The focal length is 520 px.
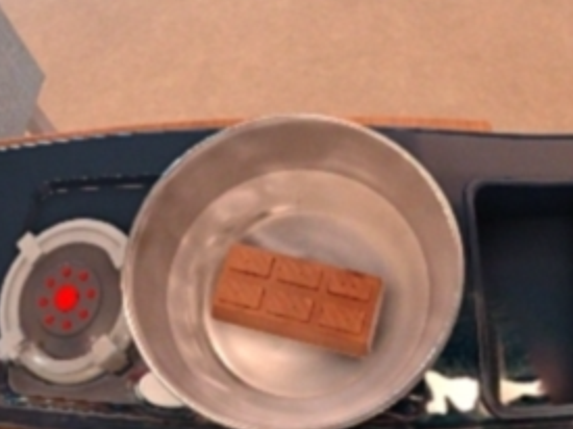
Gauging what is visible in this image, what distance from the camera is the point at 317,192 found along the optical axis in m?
0.23

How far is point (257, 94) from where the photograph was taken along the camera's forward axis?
1255 millimetres

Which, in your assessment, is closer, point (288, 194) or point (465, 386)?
point (465, 386)

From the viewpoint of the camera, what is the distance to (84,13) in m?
1.50

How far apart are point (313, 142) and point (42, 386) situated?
0.17 metres

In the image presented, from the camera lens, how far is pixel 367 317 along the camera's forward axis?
195 millimetres

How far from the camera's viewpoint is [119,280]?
232mm

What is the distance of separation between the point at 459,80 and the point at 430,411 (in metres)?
1.18

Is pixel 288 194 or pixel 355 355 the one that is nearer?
pixel 355 355

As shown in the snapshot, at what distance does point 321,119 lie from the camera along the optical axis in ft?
0.64

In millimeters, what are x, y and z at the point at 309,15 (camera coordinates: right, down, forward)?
(55, -554, 1373)

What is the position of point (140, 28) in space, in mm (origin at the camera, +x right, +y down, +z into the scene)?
(-427, -551, 1423)

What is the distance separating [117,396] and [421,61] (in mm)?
1229

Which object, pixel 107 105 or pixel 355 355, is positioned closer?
pixel 355 355

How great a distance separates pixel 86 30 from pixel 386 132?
4.823ft

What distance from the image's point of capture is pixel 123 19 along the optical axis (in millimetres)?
1452

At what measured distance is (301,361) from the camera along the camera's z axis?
0.20m
